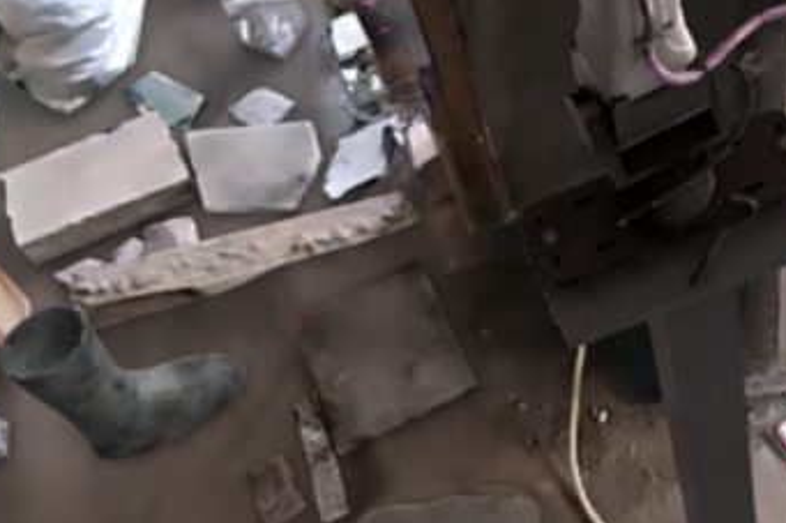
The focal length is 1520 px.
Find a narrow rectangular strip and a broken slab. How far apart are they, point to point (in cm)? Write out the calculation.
Narrow rectangular strip: at (328, 491), depth ~ 229.1 cm
Broken slab: at (291, 167), depth ~ 262.4 cm
Gap across the image ~ 50.4 cm
Depth gap = 262.4 - 229.1 = 33.3 cm
Straight-line distance = sqrt(gap across the image**2 + depth gap**2) = sqrt(50.4**2 + 33.3**2) = 60.4 cm
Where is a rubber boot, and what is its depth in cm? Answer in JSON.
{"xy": [118, 399], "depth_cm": 229.8}
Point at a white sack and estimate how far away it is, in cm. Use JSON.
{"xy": [77, 5], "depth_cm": 277.6}
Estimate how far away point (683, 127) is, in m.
0.999
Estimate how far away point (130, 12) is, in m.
2.899
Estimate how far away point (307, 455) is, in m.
2.329
